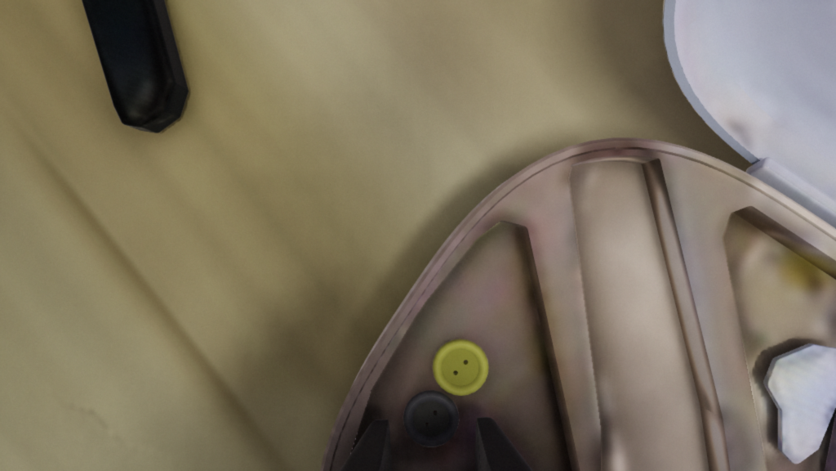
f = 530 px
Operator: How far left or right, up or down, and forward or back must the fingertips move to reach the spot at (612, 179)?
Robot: Right 3.7 cm, up 4.6 cm and forward 2.5 cm
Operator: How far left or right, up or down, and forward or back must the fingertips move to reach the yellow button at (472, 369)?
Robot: Right 0.8 cm, up 1.1 cm and forward 0.9 cm
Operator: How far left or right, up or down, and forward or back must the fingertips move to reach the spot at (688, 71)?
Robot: Right 4.9 cm, up 6.7 cm and forward 2.7 cm
